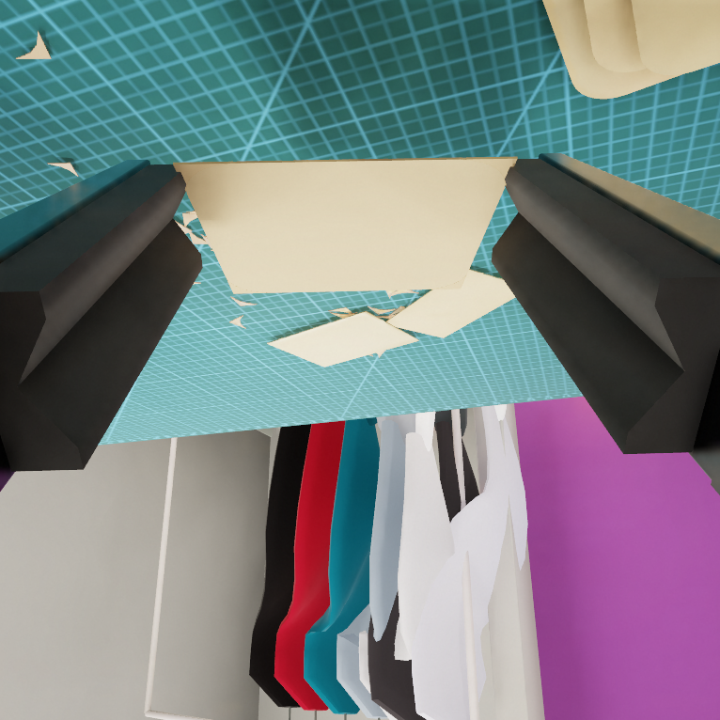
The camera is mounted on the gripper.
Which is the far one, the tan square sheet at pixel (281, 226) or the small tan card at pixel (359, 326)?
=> the small tan card
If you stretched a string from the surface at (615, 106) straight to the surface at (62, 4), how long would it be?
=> 12.5 centimeters
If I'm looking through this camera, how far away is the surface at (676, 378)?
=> 6.5 centimeters
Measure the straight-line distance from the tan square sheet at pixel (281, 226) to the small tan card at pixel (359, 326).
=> 14.0 centimeters
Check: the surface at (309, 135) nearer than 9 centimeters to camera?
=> no
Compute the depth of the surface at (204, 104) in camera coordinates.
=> 15.4 centimeters
